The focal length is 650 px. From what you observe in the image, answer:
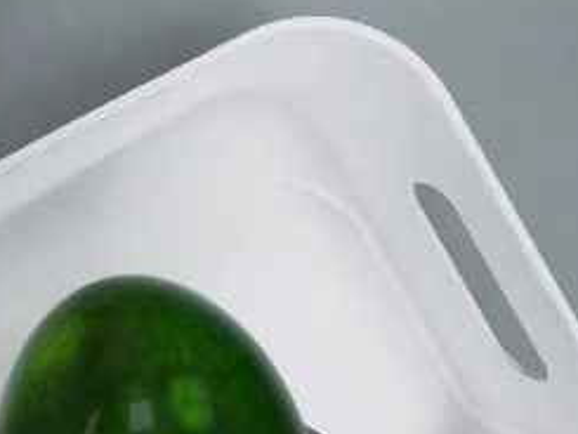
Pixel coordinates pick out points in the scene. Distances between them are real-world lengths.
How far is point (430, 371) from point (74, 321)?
20.9 centimetres

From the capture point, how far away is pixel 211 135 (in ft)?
0.827

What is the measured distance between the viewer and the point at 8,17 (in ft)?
0.744

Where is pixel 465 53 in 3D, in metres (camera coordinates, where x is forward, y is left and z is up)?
(0.284, -0.068, 0.067)

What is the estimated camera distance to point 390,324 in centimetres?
28.2

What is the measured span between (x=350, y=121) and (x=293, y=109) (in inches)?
1.26

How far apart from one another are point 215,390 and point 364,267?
18.2cm

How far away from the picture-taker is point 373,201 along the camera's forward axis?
0.251 meters

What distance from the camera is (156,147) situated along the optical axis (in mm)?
245

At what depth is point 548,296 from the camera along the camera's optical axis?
0.640 feet

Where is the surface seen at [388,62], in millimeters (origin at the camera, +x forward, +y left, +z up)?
(182, -25, 42)

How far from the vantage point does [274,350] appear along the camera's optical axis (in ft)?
0.882

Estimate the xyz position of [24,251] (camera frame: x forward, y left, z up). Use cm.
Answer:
(23.5, 10.0, -1.4)

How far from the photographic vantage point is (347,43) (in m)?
0.180

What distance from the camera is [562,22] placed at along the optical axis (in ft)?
0.967
